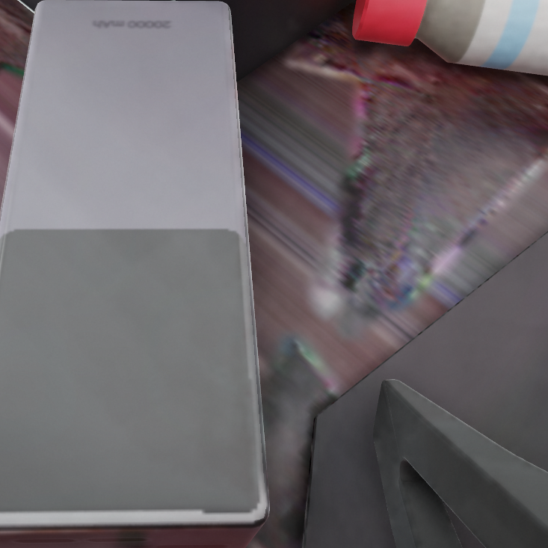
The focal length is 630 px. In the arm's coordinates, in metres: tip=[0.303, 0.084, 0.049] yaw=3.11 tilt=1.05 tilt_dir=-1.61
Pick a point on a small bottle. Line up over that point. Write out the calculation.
Small bottle: at (512, 27)
Going straight down, the gripper lands at: (168, 454)
Gap right in the picture ≈ 0.107 m
Gap up in the picture ≈ 0.127 m
Picture right, in the arm's axes = (cos(yaw), sin(yaw)) = (cos(3.11), sin(3.11)) = (-1.000, 0.032)
Picture up, in the arm's axes = (-sin(yaw), cos(yaw)) = (-0.032, -1.000)
Move = gap right × picture right + gap up × picture up = 0.107 × (-1.000, 0.032) + 0.127 × (-0.032, -1.000) = (-0.111, -0.124) m
New position = tip + move = (0.303, 0.084) + (-0.111, -0.124) = (0.192, -0.040) m
Distance to move = √((-0.111)² + (-0.124)²) = 0.166 m
Lined up before the move (within 0.02 m)? 0.166 ≥ 0.02, so no
